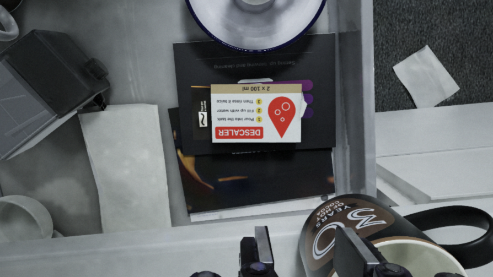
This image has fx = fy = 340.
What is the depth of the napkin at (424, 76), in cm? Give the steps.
True size ≈ 18.8 cm
Edge pixels: (410, 55), (440, 101)
Apparent size = √((440 - 410)² + (101 - 55)²) = 55 px
Depth = focal length × true size / apparent size = 340 × 18.8 / 55 = 116.2 cm
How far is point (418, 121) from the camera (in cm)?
80.1
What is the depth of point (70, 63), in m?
0.385
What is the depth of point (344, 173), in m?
0.468
